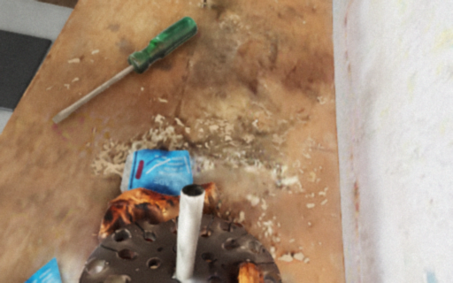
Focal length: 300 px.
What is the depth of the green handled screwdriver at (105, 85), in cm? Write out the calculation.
Actual size ≈ 19.3 cm
Opposite edges: (56, 122), (194, 21)
Size in pixels = √((194 - 56)² + (122 - 21)²) = 171 px
Depth = focal length × actual size / size in pixels = 300 × 19.3 / 171 = 33.9 cm
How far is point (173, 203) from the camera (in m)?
0.27
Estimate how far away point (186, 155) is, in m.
0.30
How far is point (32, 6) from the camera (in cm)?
74.0
